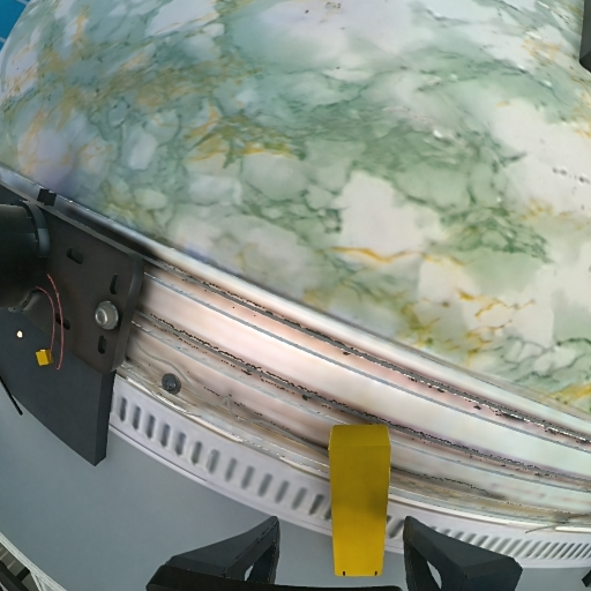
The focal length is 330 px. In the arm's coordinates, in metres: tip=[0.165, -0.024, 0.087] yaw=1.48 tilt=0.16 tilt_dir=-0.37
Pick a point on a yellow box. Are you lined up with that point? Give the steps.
Yellow box: at (360, 553)
Going straight down, the gripper lands at: (341, 515)
Gap right in the picture ≈ 0.011 m
Gap up in the picture ≈ -0.033 m
Picture right, in the arm's axes = (cos(yaw), sin(yaw)) = (cos(1.48), sin(1.48)) = (0.091, 0.996)
Picture up, in the arm's axes = (-sin(yaw), cos(yaw)) = (-0.996, 0.091)
Move = gap right · picture right + gap up · picture up = 0.011 · (0.091, 0.996) + (-0.033) · (-0.996, 0.091) = (0.034, 0.008) m
Goal = tip + move = (0.165, -0.024) + (0.034, 0.008) = (0.199, -0.016) m
Distance to move = √(0.034² + 0.008²) = 0.035 m
Lined up (within 0.02 m)? 0.035 ≥ 0.02, so no
